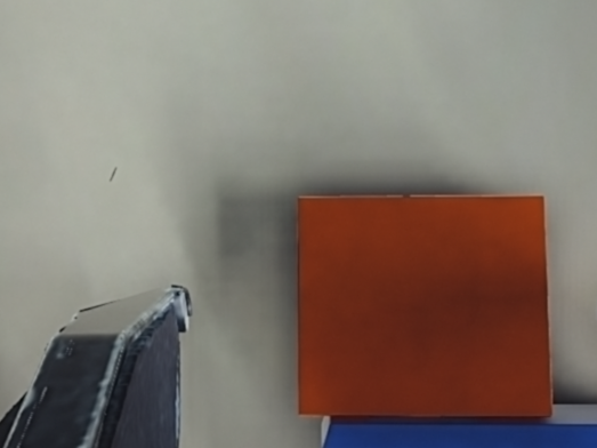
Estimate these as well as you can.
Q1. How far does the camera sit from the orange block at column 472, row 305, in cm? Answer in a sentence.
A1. In this image, the depth of the orange block at column 472, row 305 is roughly 11.7 centimetres.

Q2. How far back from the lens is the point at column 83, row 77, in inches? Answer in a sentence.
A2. The distance between the lens and the point at column 83, row 77 is 5.3 inches.

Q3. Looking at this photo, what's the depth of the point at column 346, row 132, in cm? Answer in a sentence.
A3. The point at column 346, row 132 has a depth from the camera of 13.4 centimetres.

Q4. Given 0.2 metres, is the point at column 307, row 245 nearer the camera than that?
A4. Yes.

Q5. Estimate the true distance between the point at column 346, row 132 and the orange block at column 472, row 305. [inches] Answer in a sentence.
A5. The direct distance between the point at column 346, row 132 and the orange block at column 472, row 305 works out to 1.3 inches.

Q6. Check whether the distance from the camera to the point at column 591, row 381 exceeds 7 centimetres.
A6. Yes.

